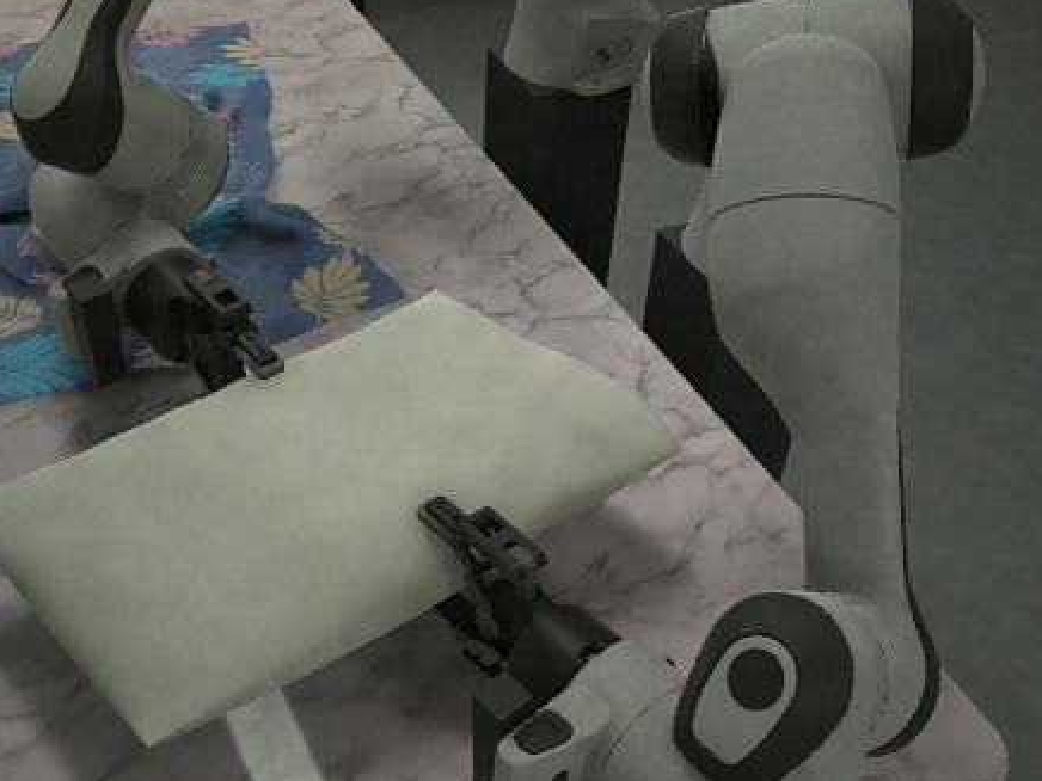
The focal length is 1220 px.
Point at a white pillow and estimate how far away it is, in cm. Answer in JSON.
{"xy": [264, 529], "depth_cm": 78.2}
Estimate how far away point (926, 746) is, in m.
0.86
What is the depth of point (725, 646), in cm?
65.1
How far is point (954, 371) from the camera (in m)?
2.37
